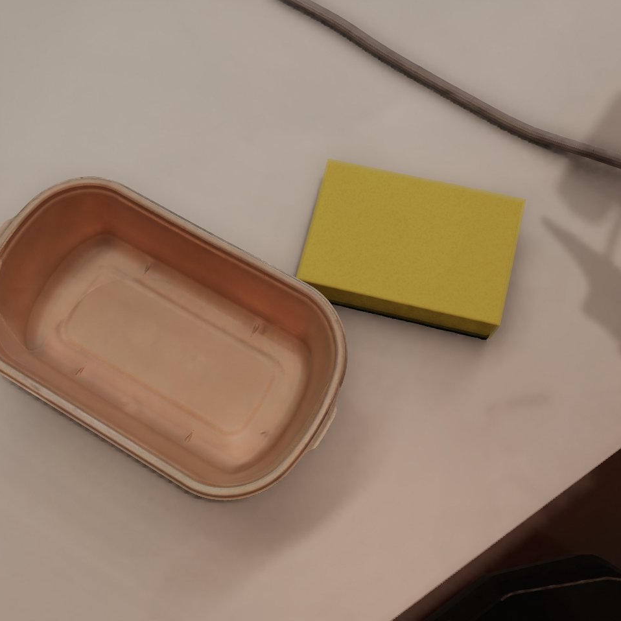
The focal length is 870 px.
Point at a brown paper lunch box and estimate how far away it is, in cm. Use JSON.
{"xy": [207, 336], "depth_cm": 47.3}
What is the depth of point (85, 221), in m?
0.475
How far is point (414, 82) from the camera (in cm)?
50.9
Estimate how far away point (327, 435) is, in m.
0.456
